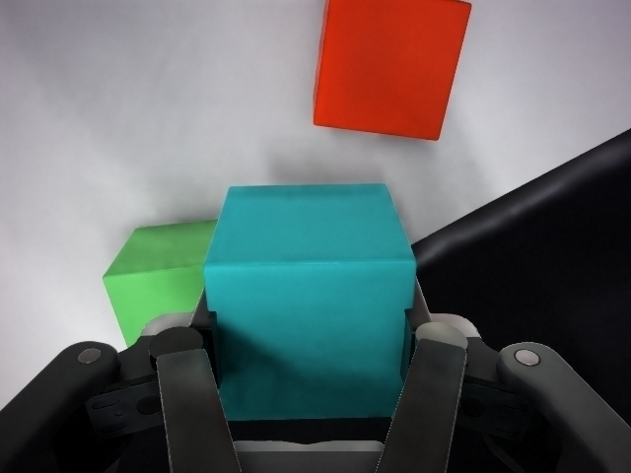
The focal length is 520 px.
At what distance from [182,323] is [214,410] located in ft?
0.129

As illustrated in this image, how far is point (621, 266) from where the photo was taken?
26.9cm

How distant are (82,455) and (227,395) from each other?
4.1 cm

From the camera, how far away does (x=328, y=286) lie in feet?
0.436

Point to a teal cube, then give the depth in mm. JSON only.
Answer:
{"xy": [289, 261], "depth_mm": 131}

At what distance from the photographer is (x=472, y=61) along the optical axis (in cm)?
25.8

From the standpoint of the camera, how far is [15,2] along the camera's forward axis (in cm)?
24.4

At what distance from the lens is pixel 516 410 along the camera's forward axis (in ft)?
0.383

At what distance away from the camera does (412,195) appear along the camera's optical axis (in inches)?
11.45

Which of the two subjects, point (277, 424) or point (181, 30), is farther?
point (277, 424)

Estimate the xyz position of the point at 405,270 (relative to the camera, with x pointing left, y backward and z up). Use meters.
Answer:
(-0.023, -0.131, -0.009)

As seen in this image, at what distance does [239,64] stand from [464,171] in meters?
0.132

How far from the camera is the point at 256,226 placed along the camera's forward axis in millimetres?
149

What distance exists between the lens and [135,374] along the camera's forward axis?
4.69 inches

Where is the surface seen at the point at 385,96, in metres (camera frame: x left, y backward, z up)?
(-0.029, -0.211, 0.057)

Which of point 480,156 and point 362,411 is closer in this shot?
point 362,411

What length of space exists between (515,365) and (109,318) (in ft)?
0.907

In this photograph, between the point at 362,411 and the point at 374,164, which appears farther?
the point at 374,164
